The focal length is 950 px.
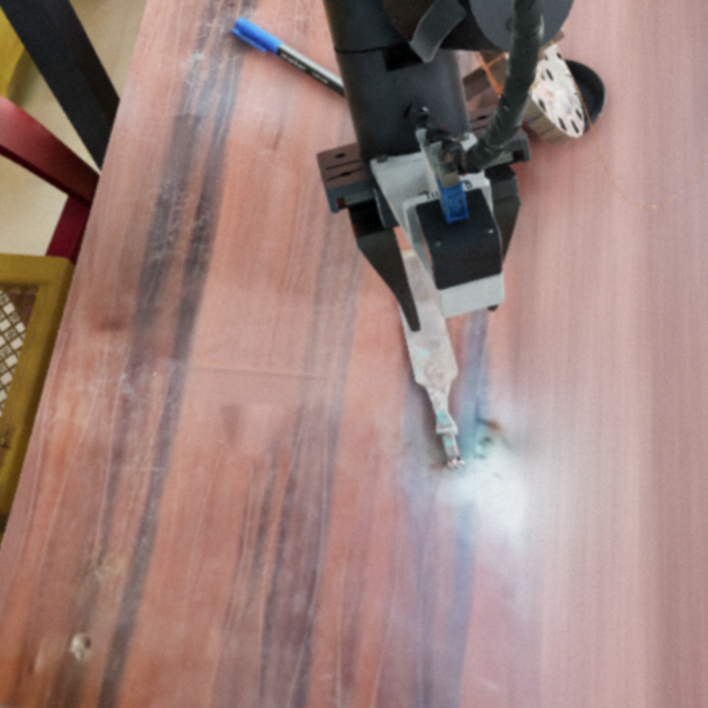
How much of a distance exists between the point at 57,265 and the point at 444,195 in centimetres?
70.1

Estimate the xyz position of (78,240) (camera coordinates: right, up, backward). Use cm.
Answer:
(-29.0, 12.0, -101.0)

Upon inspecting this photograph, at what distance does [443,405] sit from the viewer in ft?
1.875

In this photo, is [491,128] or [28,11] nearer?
[491,128]

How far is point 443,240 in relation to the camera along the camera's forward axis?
1.269 feet

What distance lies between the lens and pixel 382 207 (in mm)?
460

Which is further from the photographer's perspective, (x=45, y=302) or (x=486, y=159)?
(x=45, y=302)

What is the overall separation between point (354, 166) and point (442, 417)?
0.169 metres

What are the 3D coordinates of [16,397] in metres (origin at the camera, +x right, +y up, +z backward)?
(-0.329, -0.043, -0.935)

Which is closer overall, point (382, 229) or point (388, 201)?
point (388, 201)

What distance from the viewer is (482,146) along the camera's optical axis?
0.352 m

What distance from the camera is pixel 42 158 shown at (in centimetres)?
93.6

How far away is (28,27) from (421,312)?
0.566 m

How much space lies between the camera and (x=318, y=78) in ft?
2.245

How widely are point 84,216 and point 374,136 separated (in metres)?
0.636

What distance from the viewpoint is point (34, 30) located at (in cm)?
93.5

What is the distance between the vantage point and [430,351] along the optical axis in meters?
0.591
